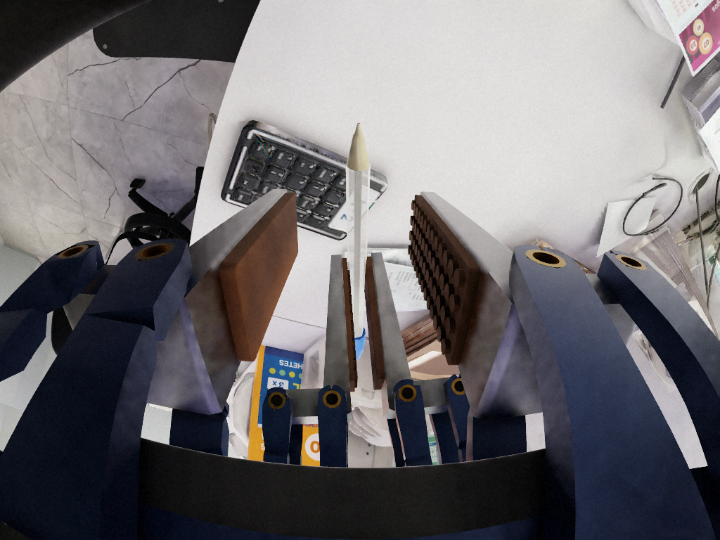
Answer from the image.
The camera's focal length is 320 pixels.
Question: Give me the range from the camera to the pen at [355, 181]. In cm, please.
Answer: 9.9cm.

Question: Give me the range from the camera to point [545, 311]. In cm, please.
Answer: 2.7cm.

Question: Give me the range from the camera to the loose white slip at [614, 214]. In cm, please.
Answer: 31.5cm.

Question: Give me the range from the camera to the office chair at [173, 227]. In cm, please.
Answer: 118.8cm.

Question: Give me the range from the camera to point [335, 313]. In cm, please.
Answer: 12.3cm.

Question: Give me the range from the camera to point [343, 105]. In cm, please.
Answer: 23.3cm.

